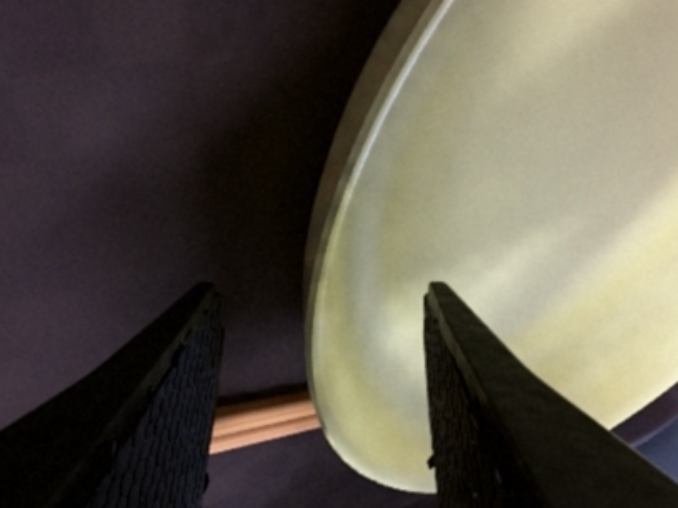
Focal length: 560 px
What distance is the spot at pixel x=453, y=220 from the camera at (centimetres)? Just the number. 13.1
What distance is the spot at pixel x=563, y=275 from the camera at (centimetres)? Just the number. 16.9
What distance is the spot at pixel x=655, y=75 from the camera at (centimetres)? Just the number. 13.4
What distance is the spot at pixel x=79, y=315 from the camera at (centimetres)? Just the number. 10.9
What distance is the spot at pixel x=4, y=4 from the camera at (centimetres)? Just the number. 7.5
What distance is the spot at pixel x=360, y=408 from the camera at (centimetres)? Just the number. 13.5
